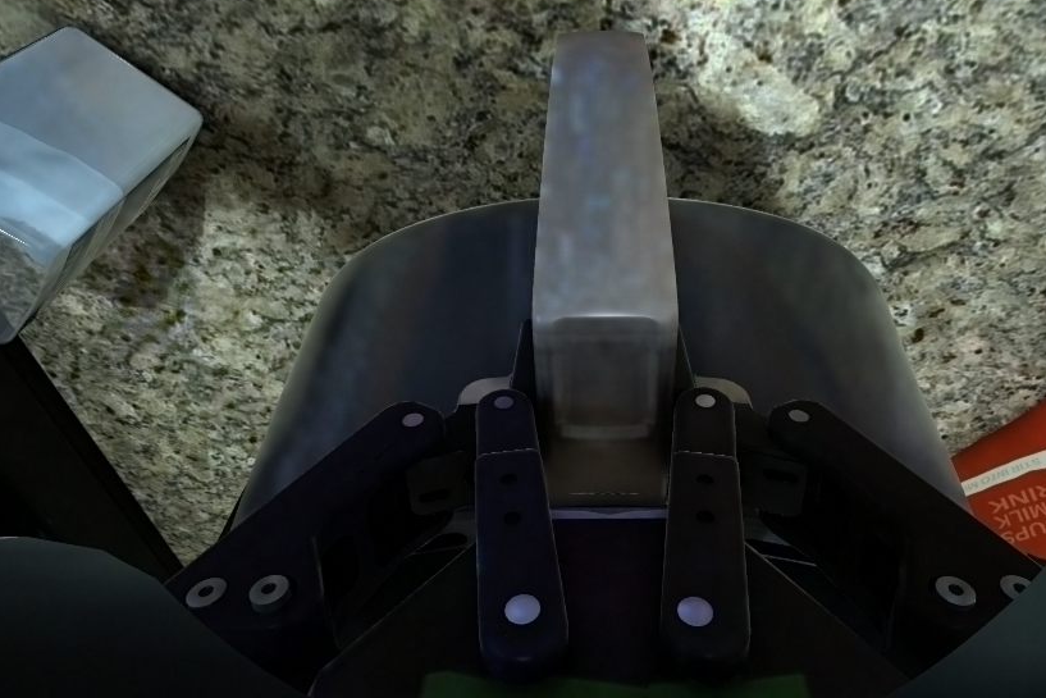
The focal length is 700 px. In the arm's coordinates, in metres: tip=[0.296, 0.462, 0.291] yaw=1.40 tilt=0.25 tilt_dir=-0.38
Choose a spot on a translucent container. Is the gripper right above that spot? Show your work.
Translucent container: at (0, 150)
Where the gripper would land: (616, 76)
Gap right in the image ~ -0.244 m
Gap up in the image ~ 0.003 m
Image right, in the arm's axes = (cos(yaw), sin(yaw)) = (cos(1.40), sin(1.40)) = (0.170, 0.985)
Image up, in the arm's axes = (-sin(yaw), cos(yaw)) = (-0.985, 0.170)
Move = gap right * image right + gap up * image up = -0.244 * (0.170, 0.985) + 0.003 * (-0.985, 0.170) = (-0.044, -0.240) m
Target = tip + move = (0.296, 0.462) + (-0.044, -0.240) = (0.252, 0.222) m
Length of the move = sqrt((-0.044)**2 + (-0.240)**2) = 0.244 m
Lined up (within 0.02 m)? 0.244 >= 0.02, so no
